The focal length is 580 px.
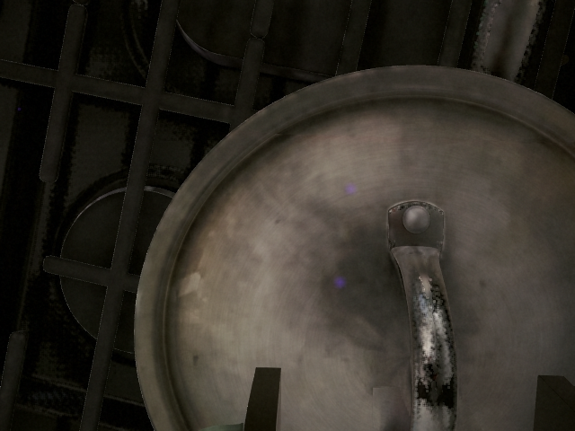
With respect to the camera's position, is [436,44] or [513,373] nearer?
[513,373]

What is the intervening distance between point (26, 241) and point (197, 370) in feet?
0.759

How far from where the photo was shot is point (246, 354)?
0.208m

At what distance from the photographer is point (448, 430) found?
0.158m

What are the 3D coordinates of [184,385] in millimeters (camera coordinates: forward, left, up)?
(220, 39, -64)

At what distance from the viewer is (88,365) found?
0.397 m

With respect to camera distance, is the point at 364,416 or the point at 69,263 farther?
the point at 69,263

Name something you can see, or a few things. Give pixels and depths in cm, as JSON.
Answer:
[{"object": "stove grate", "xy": [75, 22], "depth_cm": 32.1}]

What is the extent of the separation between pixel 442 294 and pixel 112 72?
0.954ft

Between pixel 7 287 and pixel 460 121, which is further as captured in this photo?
pixel 7 287

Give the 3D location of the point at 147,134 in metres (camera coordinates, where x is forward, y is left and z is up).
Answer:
(0.320, 0.077, 0.045)

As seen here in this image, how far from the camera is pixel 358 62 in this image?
0.339m

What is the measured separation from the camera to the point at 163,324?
215mm

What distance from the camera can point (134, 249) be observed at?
35.9cm

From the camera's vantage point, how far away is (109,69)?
1.257 ft

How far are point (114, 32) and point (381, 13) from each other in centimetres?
17.4

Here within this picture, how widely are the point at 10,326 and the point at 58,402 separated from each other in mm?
62

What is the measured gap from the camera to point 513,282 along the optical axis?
0.199m
